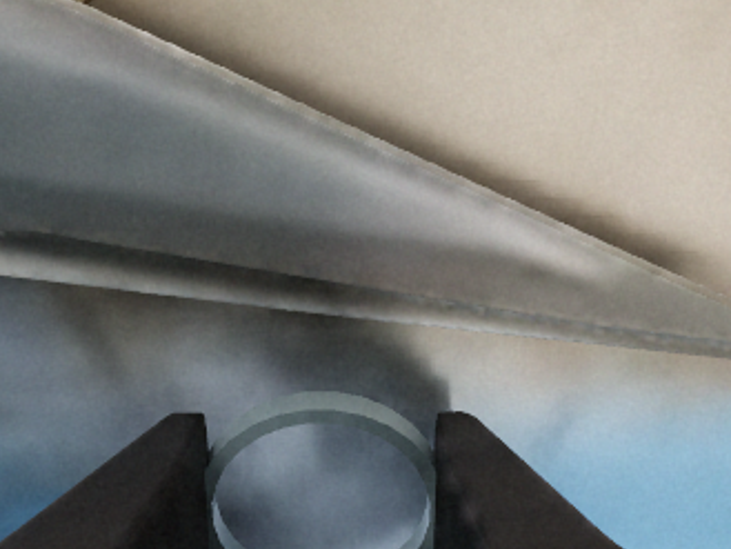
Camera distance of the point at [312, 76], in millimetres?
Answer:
93 mm.
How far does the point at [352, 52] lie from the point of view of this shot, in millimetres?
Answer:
92 mm.
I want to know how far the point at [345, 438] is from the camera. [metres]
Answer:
0.108 m.
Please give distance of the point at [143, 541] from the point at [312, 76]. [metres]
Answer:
0.036 m.
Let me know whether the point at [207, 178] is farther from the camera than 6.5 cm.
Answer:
Yes.
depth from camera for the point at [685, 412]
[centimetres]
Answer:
10.7 cm.
